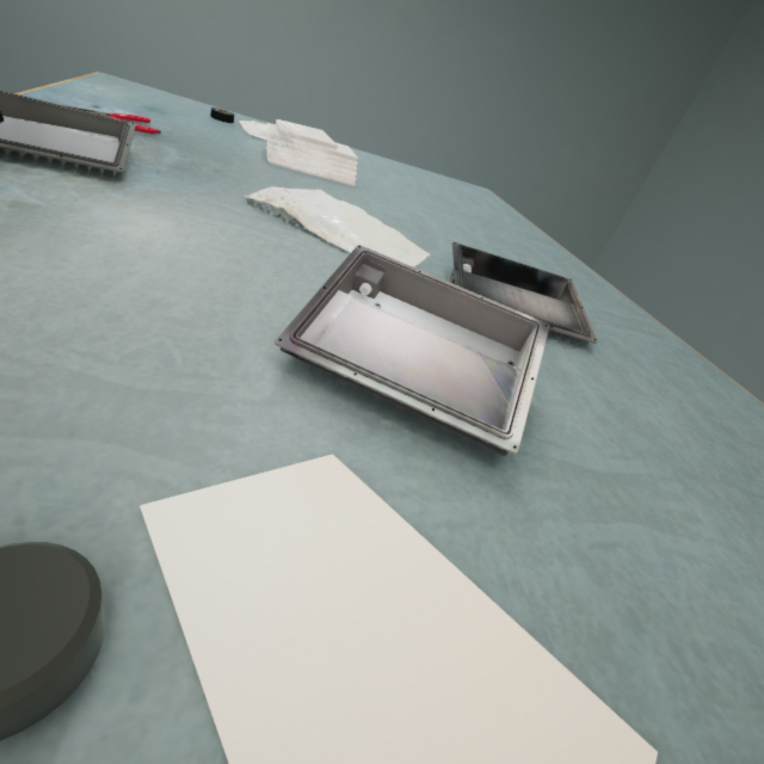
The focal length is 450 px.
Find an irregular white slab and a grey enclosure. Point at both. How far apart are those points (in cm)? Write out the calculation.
Irregular white slab: pixel (327, 222), depth ≈ 70.9 cm
Grey enclosure: pixel (486, 371), depth ≈ 40.8 cm
Offset across the image ≈ 30.3 cm
Depth offset = 70.9 - 40.8 = 30.1 cm
Straight-line distance = √(offset across the image² + depth offset²) = √(30.3² + 30.1²) = 42.7 cm
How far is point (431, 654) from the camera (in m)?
0.242
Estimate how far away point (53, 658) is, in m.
0.168
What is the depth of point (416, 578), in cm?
27.6
